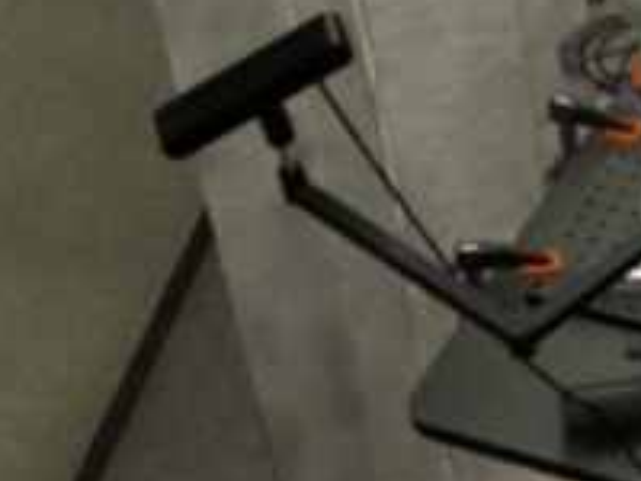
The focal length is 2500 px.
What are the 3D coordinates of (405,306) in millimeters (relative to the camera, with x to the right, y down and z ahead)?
(106, 82, 3130)

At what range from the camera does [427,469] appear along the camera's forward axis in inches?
131.90

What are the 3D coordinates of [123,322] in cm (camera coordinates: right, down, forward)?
(-29.7, 12.3, 379.7)

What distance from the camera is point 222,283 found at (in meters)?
3.825

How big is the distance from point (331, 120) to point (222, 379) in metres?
0.808

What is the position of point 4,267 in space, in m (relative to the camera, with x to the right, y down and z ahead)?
(-0.491, 0.043, 3.937)

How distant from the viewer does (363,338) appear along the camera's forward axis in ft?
10.484

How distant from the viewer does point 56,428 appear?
11.983 feet

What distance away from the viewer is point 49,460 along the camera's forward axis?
3.606m

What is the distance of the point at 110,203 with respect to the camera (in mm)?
4011

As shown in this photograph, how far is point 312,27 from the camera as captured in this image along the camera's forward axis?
1934mm

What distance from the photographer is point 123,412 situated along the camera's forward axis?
143.56 inches

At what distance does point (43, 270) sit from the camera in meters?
3.916

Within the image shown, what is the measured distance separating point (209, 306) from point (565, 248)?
139.0cm

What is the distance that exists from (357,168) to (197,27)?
0.528 m
